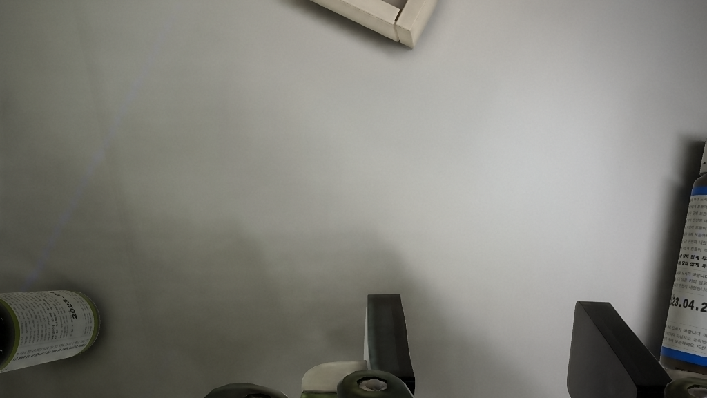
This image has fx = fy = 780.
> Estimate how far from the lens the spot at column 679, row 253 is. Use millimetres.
265 mm
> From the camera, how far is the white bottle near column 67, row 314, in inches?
10.2 in
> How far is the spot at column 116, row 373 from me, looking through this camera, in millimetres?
282 mm
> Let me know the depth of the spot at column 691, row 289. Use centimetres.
24.5 cm
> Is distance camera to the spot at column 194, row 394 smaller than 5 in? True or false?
false
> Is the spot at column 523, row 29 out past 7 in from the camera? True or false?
true
